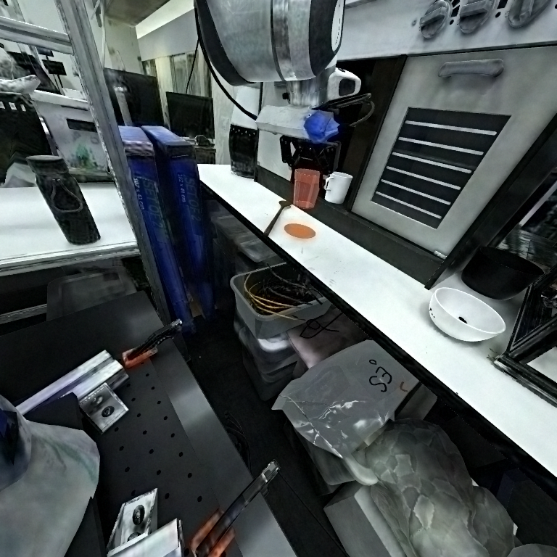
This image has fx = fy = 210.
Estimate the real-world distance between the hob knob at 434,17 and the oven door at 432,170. 25.5 cm
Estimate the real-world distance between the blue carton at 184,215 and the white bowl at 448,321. 91.7 cm
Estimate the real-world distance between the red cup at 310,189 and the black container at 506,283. 50.9 cm
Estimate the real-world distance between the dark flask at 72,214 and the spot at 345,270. 77.5 cm
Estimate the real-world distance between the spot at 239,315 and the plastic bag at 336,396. 88.0 cm
